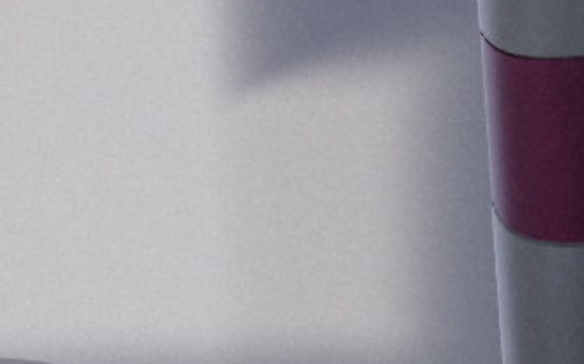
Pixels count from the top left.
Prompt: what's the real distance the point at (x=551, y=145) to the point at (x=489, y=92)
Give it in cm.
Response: Best guess: 0.7 centimeters.

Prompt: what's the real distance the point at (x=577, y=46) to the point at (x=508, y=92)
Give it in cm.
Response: Best guess: 0.6 centimeters.

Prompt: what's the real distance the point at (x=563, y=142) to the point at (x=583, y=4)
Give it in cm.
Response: Best guess: 0.9 centimeters.

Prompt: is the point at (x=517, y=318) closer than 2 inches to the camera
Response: Nope.

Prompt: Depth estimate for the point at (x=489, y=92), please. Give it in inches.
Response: It's about 3.5 inches away.

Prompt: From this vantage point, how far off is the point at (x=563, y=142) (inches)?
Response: It's roughly 3.4 inches from the lens.

